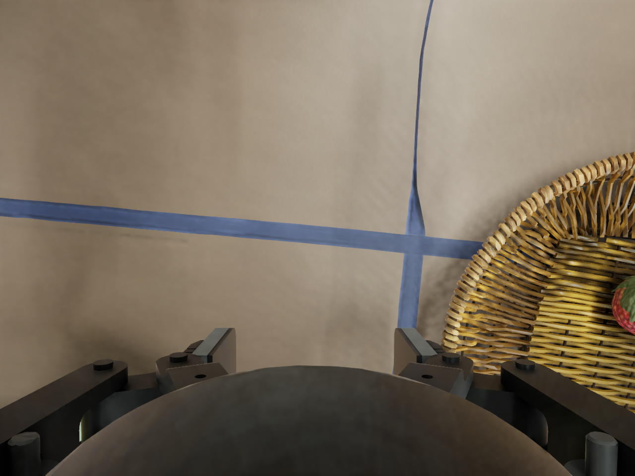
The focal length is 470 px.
How far is the brown wicker basket near [564, 251] from where the picture was taken (millimeters)?
=> 241
Checking: how far is the point at [104, 425] from my camera right now (millimeters)?
=> 120
Roughly how far is the brown wicker basket near [564, 251] from the point at [442, 136] in the actual scene (millimeters)?
=> 86
How far is the point at [368, 44] from the point at [10, 222] (millimeters)?
=> 218
What's the distance to the point at [10, 222] from the camera position (millimeters)?
=> 258
Kindly provide the distance between the point at [95, 35] and the point at [104, 425]. Give it in millimeters.
=> 214
From the camera, how far is the point at [368, 44] (millimeters)?
=> 248
Checking: how far is the point at [33, 382] from my camera right now (millimeters)?
=> 263
